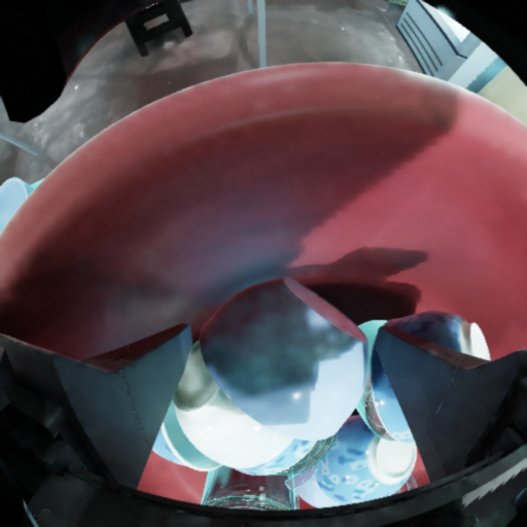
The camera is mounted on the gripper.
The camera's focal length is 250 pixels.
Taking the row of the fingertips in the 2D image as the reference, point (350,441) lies below it.
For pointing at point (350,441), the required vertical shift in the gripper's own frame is down.
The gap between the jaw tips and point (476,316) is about 15 cm.
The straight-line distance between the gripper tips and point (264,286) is 3 cm.
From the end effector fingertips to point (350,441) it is 10 cm.
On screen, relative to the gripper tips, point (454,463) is lower.
